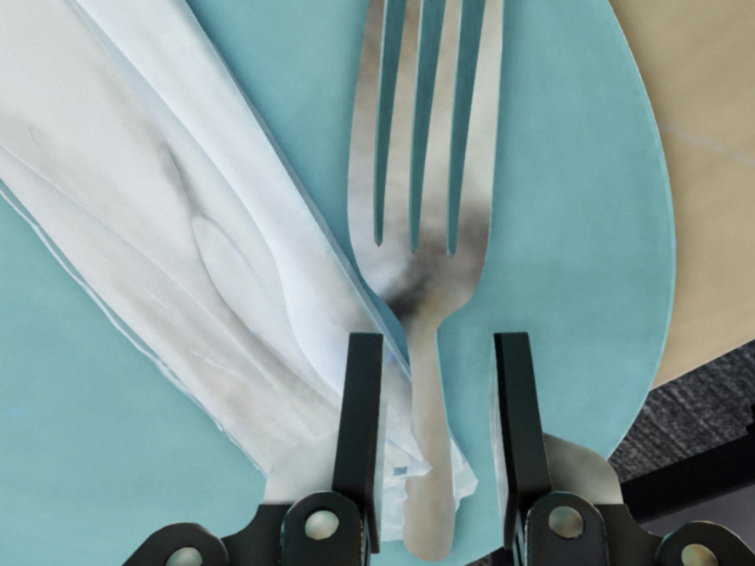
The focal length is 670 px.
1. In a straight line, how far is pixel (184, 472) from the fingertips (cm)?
Approx. 10.4 cm.
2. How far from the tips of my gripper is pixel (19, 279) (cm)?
Approx. 9.5 cm.
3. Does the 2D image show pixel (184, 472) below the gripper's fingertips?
Yes.
